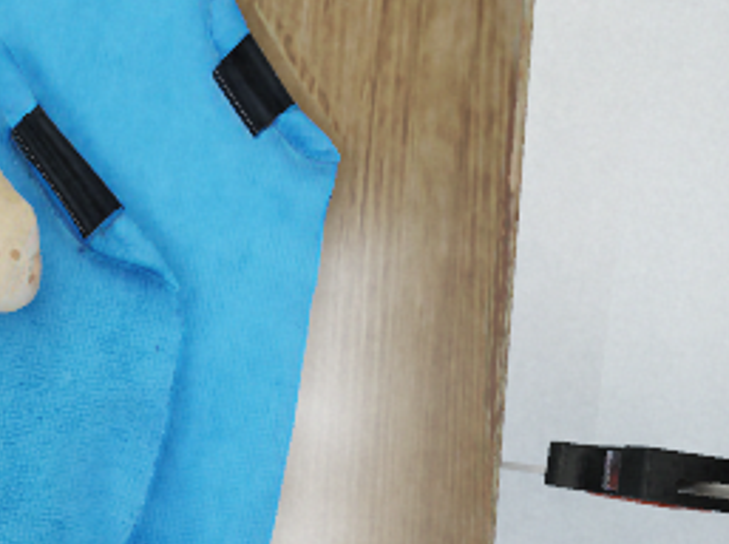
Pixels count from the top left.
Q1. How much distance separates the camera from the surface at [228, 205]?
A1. approx. 8.5 inches

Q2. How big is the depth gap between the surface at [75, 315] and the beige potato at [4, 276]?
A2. approx. 1.3 inches

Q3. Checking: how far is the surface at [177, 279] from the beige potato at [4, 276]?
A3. approx. 2.6 inches

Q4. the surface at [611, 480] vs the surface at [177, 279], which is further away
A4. the surface at [611, 480]

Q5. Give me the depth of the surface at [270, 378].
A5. approx. 8.1 inches

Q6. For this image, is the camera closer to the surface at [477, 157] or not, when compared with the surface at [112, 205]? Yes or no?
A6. no

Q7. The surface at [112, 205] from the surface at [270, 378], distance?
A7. approx. 3.4 inches

